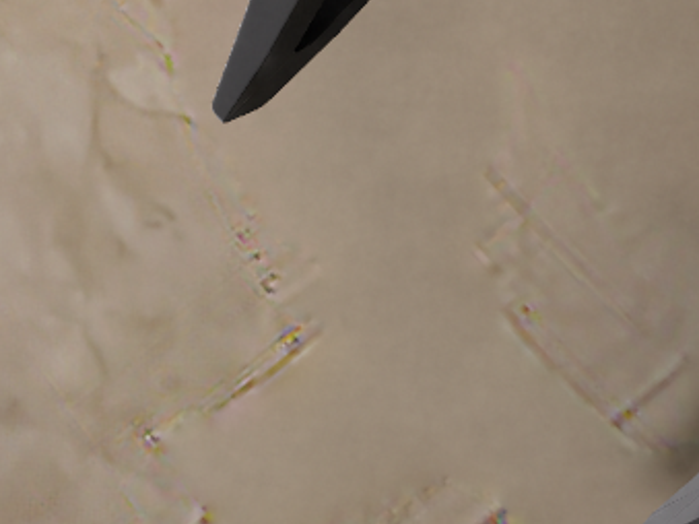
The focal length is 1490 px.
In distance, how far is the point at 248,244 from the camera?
3.594 ft

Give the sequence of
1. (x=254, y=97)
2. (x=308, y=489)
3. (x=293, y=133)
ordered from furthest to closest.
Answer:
(x=293, y=133) > (x=308, y=489) > (x=254, y=97)

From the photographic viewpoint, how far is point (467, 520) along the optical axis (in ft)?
3.399

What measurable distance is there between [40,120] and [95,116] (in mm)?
43

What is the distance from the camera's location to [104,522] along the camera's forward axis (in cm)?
105.0

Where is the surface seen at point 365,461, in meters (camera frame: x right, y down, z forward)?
(0.012, 0.140, 1.050)

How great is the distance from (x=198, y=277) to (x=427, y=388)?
186 millimetres

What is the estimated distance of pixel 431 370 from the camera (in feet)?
3.492

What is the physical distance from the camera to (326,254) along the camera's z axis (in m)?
1.090

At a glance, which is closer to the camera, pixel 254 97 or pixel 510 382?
pixel 254 97

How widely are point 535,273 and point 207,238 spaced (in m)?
0.240

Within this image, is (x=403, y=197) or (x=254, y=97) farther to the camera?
(x=403, y=197)

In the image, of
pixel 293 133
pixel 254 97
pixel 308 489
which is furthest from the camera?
pixel 293 133

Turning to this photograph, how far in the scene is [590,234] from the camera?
3.557 ft

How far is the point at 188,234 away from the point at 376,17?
21.9cm

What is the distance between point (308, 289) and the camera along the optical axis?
1084mm

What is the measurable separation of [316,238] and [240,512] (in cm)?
20.6

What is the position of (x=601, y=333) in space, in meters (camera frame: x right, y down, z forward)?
(0.178, 0.050, 1.065)

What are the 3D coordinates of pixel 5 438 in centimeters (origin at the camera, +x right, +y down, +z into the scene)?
(-24.8, 12.7, 106.9)

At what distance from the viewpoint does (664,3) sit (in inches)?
44.37

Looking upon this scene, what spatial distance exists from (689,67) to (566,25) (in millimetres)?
96

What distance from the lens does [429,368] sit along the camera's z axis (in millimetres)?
1065
